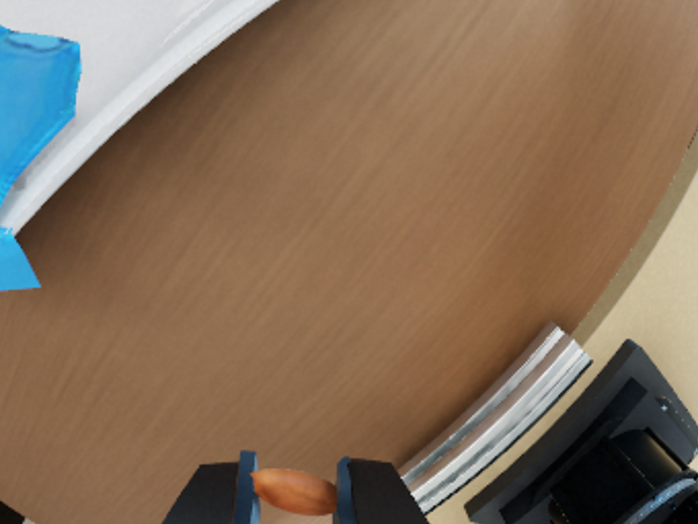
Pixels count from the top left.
How far am I from the silver aluminium bar seen at (559, 368), measured at the fingertips? Report lengths in m.
0.127m
